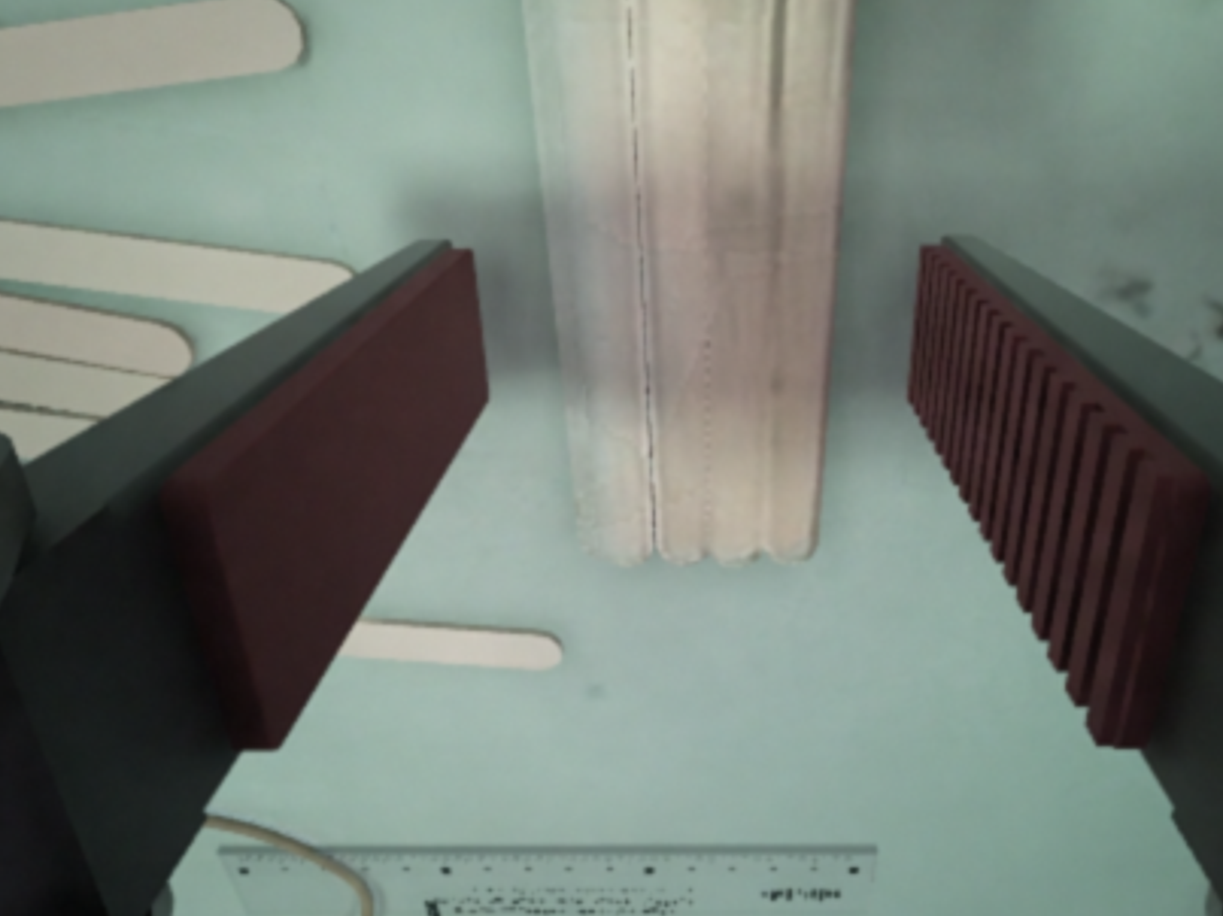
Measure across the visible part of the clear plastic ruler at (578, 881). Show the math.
Physical size ≈ 12.8 cm
Endpoints: (358, 884), (873, 878)
Size in the image = √((873 − 358)² + (884 − 878)²) = 515 px
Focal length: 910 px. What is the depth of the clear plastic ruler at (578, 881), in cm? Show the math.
Depth = focal length × physical size / size in the image = 910 × 12.8 / 515 = 22.6 cm
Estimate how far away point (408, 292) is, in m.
0.097
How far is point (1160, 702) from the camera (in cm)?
6.1
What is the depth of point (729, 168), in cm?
13.0
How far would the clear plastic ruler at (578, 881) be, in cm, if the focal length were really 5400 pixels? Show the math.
Depth = focal length × physical size / size in the image = 5400 × 12.8 / 515 = 134.2 cm
